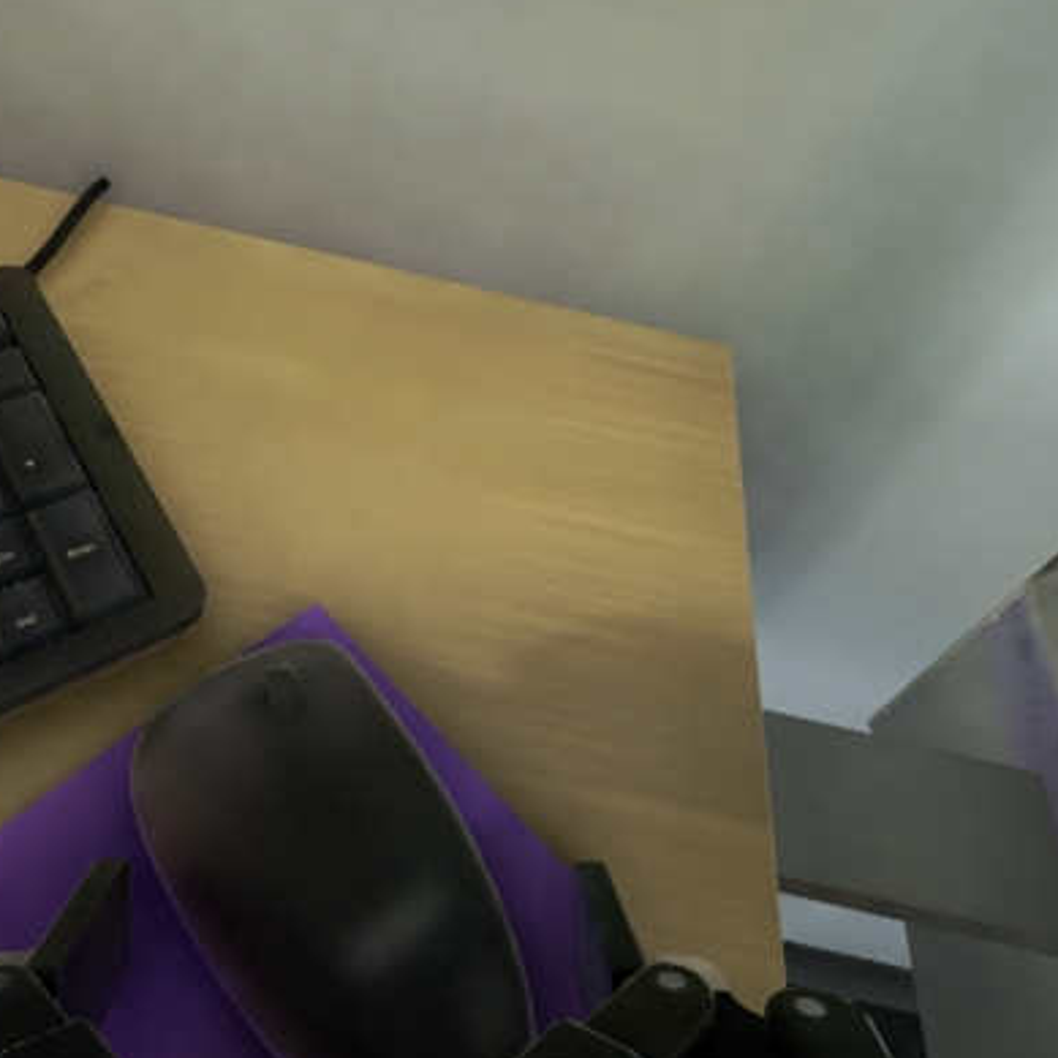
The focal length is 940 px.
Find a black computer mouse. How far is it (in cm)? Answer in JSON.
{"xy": [311, 966], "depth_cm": 17.4}
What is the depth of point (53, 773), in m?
0.224
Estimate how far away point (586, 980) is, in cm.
16.7
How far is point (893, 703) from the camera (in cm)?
39.0
